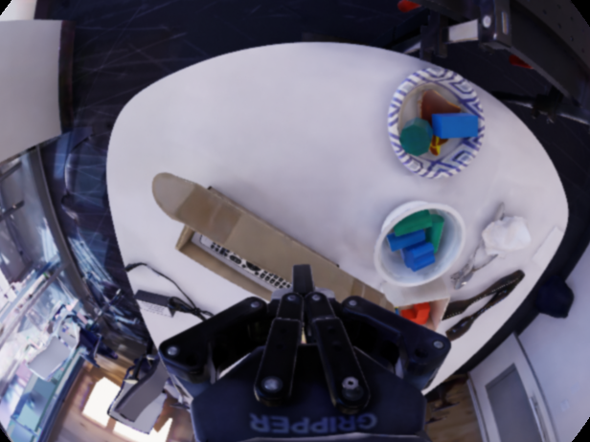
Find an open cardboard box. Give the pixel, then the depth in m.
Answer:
(220, 228), 0.211 m

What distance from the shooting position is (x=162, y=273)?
483 mm

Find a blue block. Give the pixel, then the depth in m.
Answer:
(465, 126), 0.248 m

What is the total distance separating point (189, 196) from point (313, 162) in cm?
19.1

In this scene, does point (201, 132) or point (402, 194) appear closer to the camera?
point (201, 132)

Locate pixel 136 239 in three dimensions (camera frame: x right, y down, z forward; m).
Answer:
(-0.331, 0.039, 0.440)

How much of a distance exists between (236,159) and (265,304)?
0.273 m

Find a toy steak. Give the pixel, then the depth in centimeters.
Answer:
(429, 99), 26.1 centimeters

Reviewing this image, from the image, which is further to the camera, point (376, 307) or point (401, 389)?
point (376, 307)

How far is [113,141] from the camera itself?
0.331 m

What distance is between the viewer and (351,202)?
1.210 feet

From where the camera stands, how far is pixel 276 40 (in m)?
0.826

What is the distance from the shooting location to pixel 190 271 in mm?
471

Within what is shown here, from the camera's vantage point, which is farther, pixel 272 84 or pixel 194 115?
pixel 194 115

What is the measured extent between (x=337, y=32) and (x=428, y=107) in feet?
2.678

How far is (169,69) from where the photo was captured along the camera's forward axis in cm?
88.7

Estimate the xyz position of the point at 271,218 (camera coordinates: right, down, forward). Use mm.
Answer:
(-38, -4, 393)

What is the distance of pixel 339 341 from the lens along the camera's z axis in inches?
3.40

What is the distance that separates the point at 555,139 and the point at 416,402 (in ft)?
6.068

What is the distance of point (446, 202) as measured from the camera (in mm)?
355
